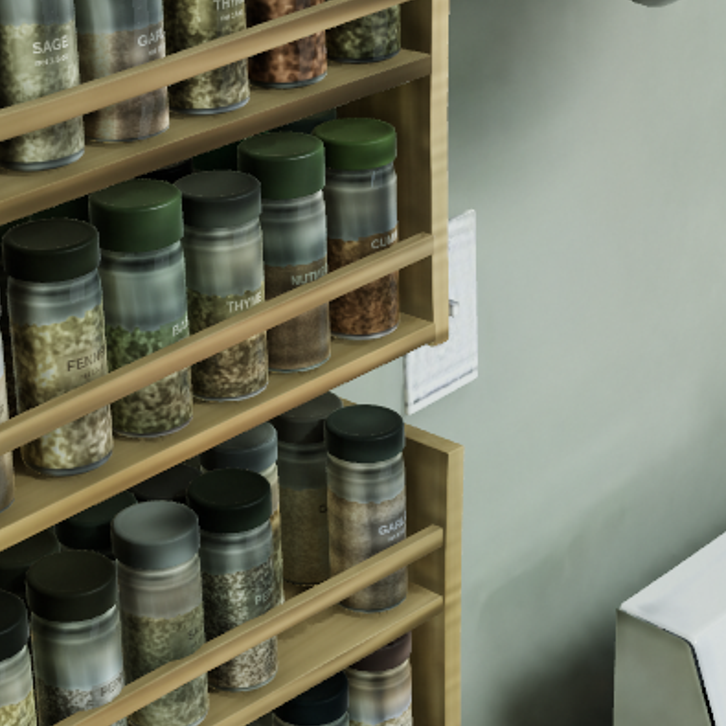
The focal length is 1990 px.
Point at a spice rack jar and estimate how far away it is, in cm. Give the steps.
Position in the image: (87, 598)
Opposite edges: (68, 549), (84, 710)
Apparent size = √((84 − 68)² + (710 − 549)²) = 162 px
True size ≈ 7.0 cm
Distance from the camera = focal length × true size ÷ apparent size = 1990 × 7.0 ÷ 162 = 86.0 cm
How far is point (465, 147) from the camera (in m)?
1.170
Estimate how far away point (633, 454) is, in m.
1.383
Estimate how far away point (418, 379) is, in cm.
116.9
